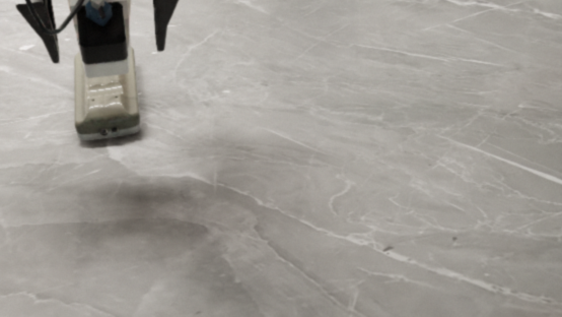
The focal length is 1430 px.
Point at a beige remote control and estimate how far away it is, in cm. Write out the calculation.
Location: (99, 102)
Edges: (74, 97), (137, 91)
Size in pixels = √((137 - 74)² + (97 - 91)²) = 63 px
Real size ≈ 4.9 cm
Distance from the camera = focal length · real size / size in pixels = 1430 · 4.9 / 63 = 111.2 cm
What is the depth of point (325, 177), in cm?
96.7
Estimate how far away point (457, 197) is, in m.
0.92
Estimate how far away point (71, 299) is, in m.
0.88
